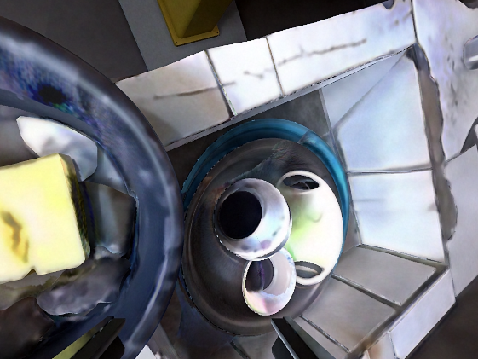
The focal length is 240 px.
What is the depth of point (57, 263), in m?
0.179
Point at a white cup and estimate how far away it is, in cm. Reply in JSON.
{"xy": [262, 221], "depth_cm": 49.0}
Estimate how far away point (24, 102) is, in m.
0.172
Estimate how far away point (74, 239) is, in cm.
18.0
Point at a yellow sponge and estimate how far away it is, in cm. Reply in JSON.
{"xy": [20, 198], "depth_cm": 17.4}
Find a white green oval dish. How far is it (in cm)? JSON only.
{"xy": [319, 211], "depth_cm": 50.0}
